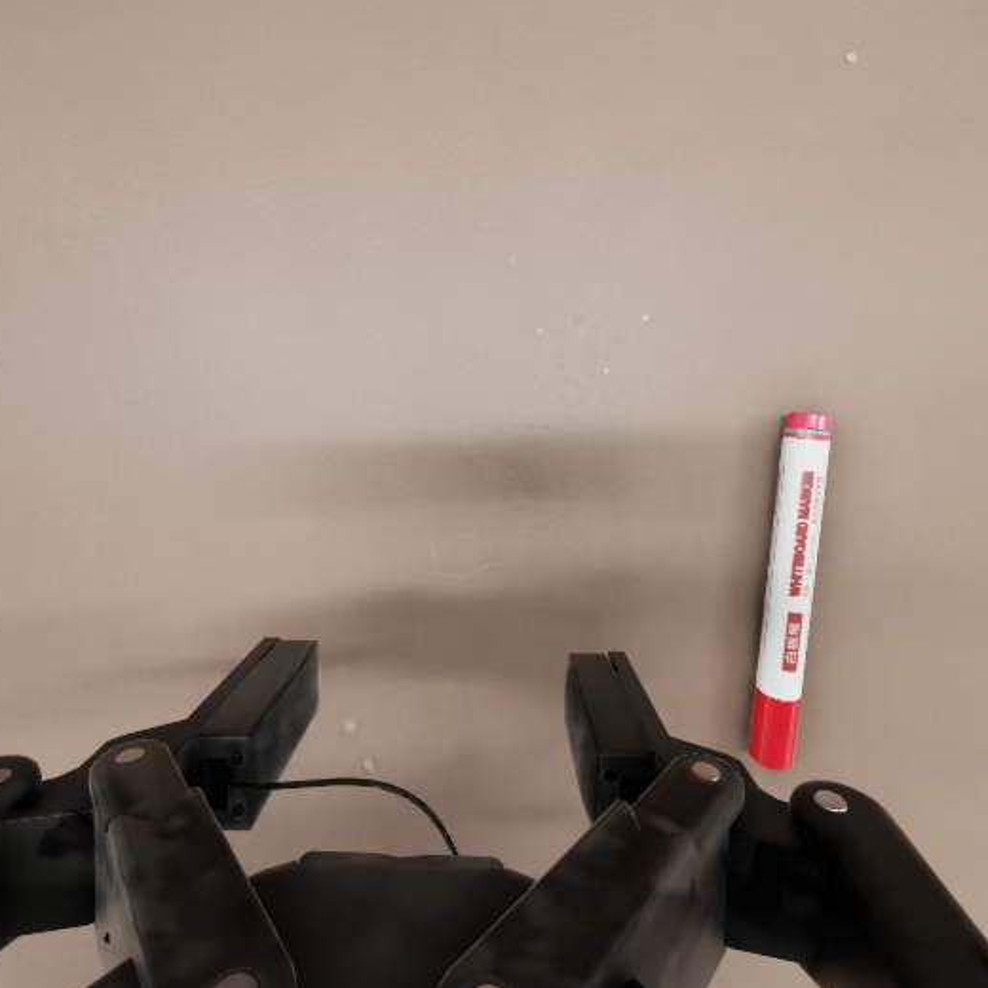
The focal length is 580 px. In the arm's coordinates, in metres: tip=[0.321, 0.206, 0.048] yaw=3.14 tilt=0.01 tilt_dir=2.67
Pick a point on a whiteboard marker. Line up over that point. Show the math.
Whiteboard marker: pixel (787, 665)
Going straight down, the gripper lands at: (459, 583)
Offset right in the image ≈ 0.130 m
Offset up in the image ≈ -0.025 m
Image right, in the arm's axes = (cos(yaw), sin(yaw)) = (cos(3.14), sin(3.14)) = (-1.000, 0.002)
Image up, in the arm's axes = (-sin(yaw), cos(yaw)) = (-0.002, -1.000)
Move = offset right × image right + offset up × image up = 0.130 × (-1.000, 0.002) + (-0.025) × (-0.002, -1.000) = (-0.130, 0.025) m
New position = tip + move = (0.321, 0.206) + (-0.130, 0.025) = (0.191, 0.231) m
Distance to move = √((-0.130)² + 0.025²) = 0.132 m
Lined up already (within 0.02 m)? 0.132 ≥ 0.02, so no
